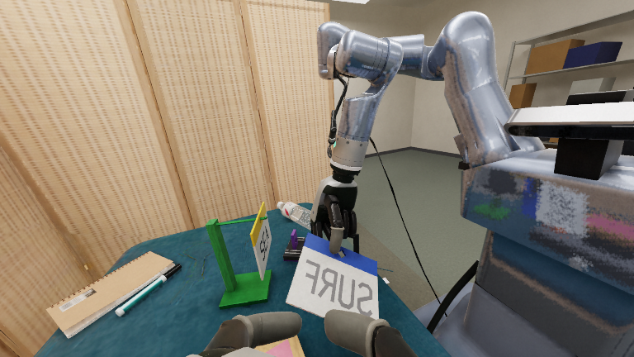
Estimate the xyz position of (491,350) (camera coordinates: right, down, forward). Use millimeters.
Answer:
(390, 384, 415)

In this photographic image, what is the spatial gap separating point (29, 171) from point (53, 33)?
1.853ft

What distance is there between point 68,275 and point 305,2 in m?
1.756

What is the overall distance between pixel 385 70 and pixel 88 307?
78.7 centimetres

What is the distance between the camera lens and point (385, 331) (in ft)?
0.304

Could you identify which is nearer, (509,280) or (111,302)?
(509,280)

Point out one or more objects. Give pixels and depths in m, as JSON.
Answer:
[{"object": "green stand", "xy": [253, 289], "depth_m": 0.439}, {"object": "sea sign", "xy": [262, 246], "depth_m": 0.393}, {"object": "brown spiral notebook", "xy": [144, 269], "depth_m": 0.536}, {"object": "surf sign", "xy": [338, 283], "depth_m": 0.275}, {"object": "clear plastic water bottle", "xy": [302, 215], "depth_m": 0.660}]

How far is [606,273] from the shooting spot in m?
0.225

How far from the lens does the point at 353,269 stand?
300 millimetres

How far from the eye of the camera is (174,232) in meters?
1.074

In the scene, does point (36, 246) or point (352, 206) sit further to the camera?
point (36, 246)

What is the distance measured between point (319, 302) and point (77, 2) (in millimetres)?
1343

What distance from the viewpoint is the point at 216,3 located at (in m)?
0.885

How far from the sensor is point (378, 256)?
4.943ft

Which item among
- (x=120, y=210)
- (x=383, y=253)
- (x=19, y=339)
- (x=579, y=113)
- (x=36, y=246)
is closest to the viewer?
(x=579, y=113)

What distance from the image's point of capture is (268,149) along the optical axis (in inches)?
45.71

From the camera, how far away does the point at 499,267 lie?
1.189 feet

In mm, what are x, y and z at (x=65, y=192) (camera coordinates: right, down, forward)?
(-1140, 65, 844)
